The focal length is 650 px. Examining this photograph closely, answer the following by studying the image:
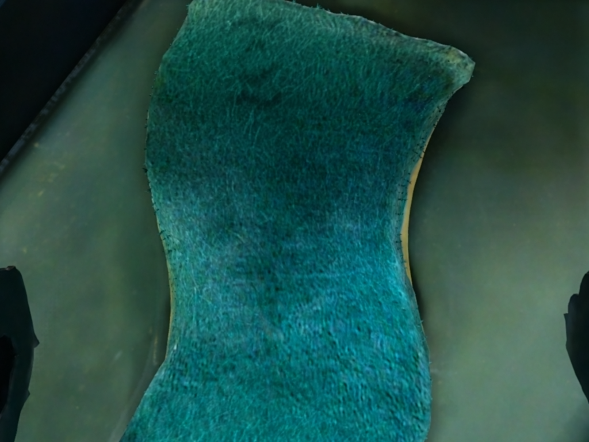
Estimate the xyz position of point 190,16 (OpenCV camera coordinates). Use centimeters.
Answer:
(-2.4, -4.7, 15.0)

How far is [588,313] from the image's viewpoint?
9.6 cm

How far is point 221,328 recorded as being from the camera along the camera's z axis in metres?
0.148

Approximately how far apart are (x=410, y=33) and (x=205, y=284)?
8.6 centimetres

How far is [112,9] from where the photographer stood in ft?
0.554

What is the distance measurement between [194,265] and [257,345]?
2.4 centimetres

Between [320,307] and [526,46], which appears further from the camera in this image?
[526,46]

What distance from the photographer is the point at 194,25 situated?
0.490 ft

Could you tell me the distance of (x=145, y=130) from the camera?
0.172 metres

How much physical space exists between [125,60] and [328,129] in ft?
0.203

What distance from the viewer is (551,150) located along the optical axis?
0.171 meters

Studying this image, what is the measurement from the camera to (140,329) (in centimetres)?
17.0

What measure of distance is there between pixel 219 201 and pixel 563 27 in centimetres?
10.3

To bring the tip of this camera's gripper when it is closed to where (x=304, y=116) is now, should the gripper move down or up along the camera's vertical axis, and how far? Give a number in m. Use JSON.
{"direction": "up", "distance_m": 0.037}

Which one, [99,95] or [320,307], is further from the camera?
[99,95]

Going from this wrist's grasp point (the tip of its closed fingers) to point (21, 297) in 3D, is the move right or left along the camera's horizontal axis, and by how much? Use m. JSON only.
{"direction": "left", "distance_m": 0.042}

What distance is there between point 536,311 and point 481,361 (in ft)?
0.064

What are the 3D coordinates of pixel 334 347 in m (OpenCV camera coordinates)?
(0.009, 0.029, 0.147)

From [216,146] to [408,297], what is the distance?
5.6cm

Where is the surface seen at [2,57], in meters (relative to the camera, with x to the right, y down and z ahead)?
(-0.066, -0.037, 0.146)

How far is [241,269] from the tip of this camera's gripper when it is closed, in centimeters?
4.8

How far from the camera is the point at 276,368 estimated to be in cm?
14.7

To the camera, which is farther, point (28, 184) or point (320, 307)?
point (28, 184)

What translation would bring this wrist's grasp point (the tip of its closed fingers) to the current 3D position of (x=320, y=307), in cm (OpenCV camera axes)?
(0.4, 0.7, 4.5)

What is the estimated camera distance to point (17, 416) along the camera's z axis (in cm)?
9.5
